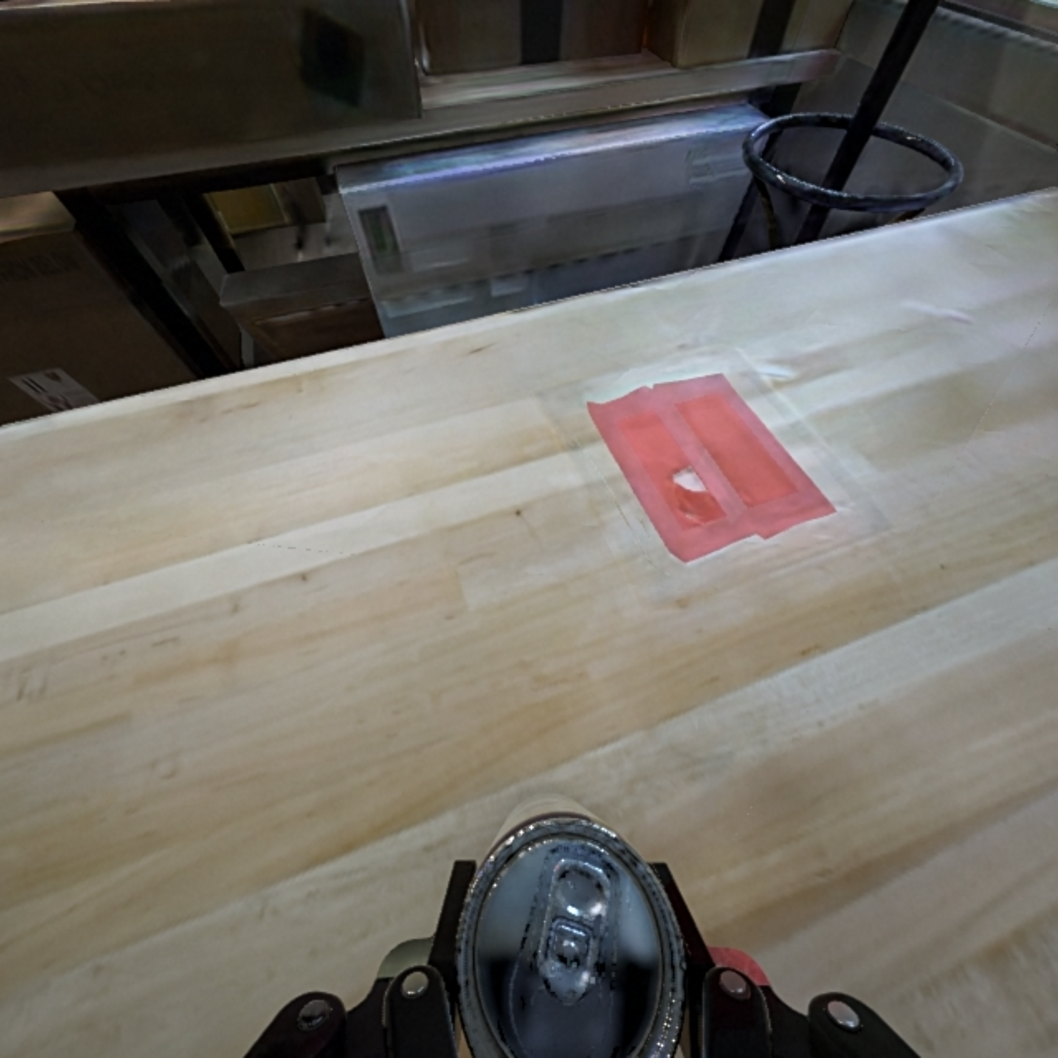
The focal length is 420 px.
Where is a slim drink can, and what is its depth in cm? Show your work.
Location: (579, 926)
Opposite edges: (459, 925), (677, 925)
Span in the image = 677 - 459 = 218 px
True span: about 5.0 cm
Distance from the camera = focal length * true span / span in the image = 420 * 5.0 / 218 = 9.6 cm
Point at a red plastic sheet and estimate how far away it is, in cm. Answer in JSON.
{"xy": [766, 495], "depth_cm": 31.5}
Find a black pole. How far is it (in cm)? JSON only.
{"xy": [842, 159], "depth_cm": 67.3}
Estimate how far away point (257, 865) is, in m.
0.21
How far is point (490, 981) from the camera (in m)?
0.10
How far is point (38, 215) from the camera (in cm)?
75.4
